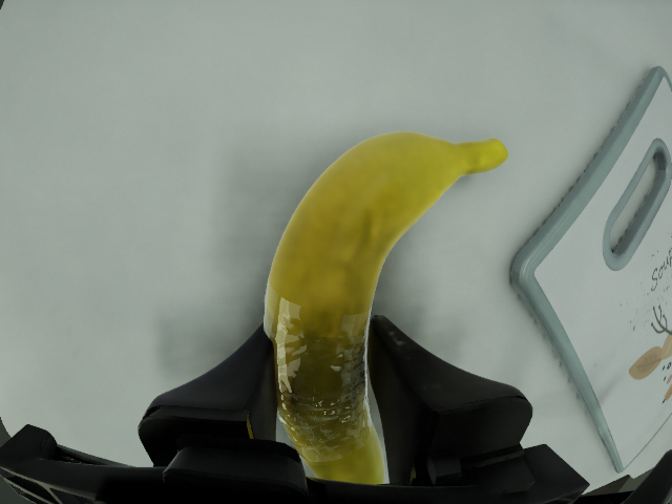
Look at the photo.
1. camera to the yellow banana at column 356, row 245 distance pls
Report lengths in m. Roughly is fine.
About 0.09 meters from the camera.
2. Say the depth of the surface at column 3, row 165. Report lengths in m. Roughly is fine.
It's 0.12 meters away.
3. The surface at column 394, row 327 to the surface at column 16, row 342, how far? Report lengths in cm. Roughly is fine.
Roughly 26 centimeters.
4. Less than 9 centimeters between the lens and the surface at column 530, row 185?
no
